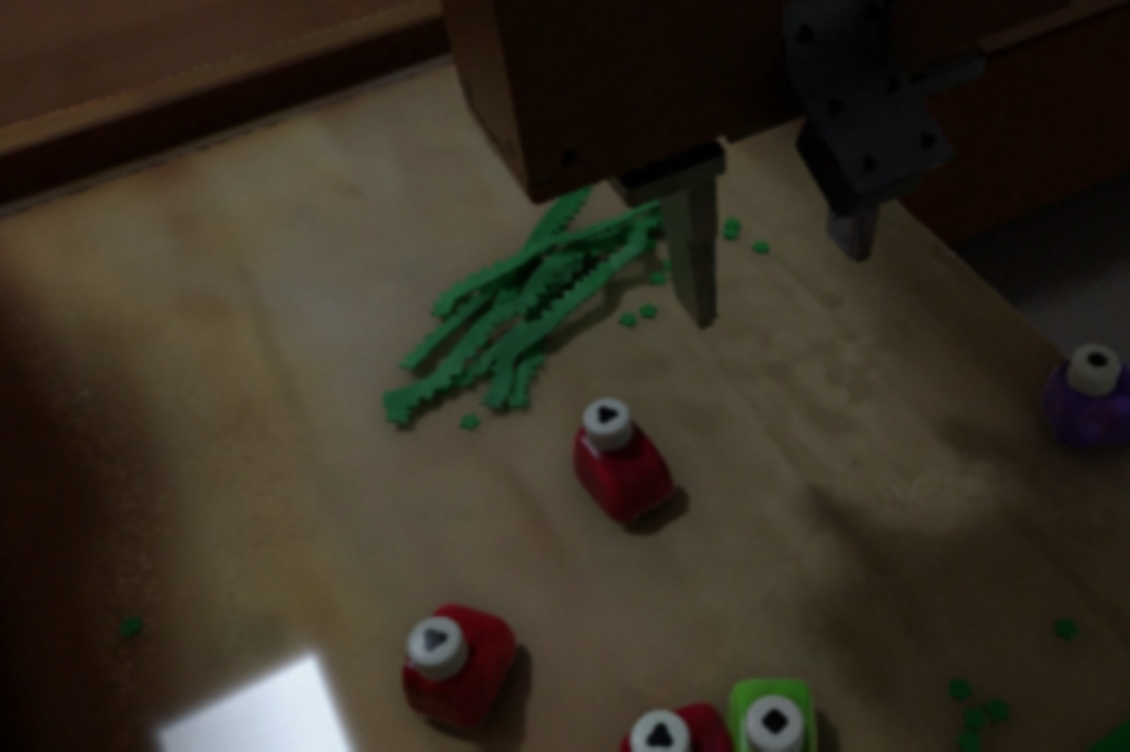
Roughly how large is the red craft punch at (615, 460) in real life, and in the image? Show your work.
Physical span ~ 3.9 cm
Opposite edges: (583, 416), (650, 509)
Span in the image = sqrt((650 - 583)**2 + (509 - 416)**2) = 115 px
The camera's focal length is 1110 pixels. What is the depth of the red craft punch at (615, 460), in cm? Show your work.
Depth = focal length * physical span / span in the image = 1110 * 3.9 / 115 = 37.6 cm
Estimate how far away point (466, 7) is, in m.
0.230
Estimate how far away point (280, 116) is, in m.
0.528
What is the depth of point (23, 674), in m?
0.340
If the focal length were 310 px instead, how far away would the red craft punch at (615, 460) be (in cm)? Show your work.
Depth = focal length * physical span / span in the image = 310 * 3.9 / 115 = 10.5 cm
